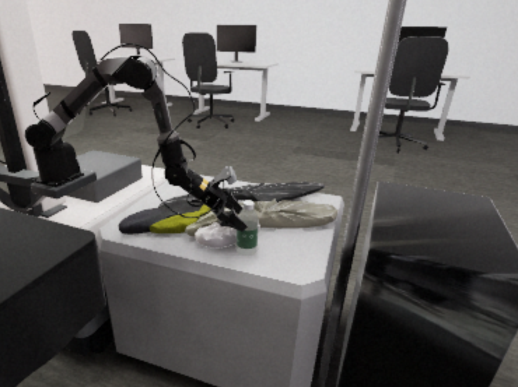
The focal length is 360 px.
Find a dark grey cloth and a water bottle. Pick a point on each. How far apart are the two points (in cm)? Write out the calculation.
Dark grey cloth: pixel (142, 222), depth ≈ 113.5 cm
Water bottle: pixel (249, 235), depth ≈ 101.2 cm
Difference in the image plane ≈ 33.2 cm
Depth difference = 113.5 - 101.2 = 12.3 cm
Total distance = √(difference in the image plane² + depth difference²) = √(33.2² + 12.3²) = 35.4 cm
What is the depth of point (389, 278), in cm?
89.6
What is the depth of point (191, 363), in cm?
120.6
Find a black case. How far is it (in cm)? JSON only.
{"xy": [426, 356], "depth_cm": 94.7}
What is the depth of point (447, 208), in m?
1.101
